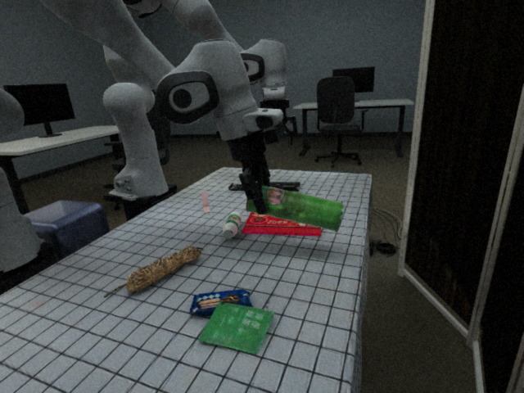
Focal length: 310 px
Any idea how far the green chips can at (321, 214) is from the blue snack packet at (208, 306)?
a. 15.7 cm
b. 28.3 cm
Answer: b
What depth would a depth sensor at the camera report for the green chips can at (321, 214)?
a. 104.9 cm
b. 170.4 cm
c. 64.5 cm
d. 276.9 cm
Answer: c
Would the green chips can at (321, 214) make it through a 3 cm-wide passage?
a. Yes
b. No
Answer: b
Is the breadth of the green flat packet at (251, 333) smaller than 7 cm?
a. Yes
b. No
Answer: b
How long do you think the green chips can at (321, 214) is?
a. 34.3 cm
b. 16.1 cm
c. 72.9 cm
Answer: b
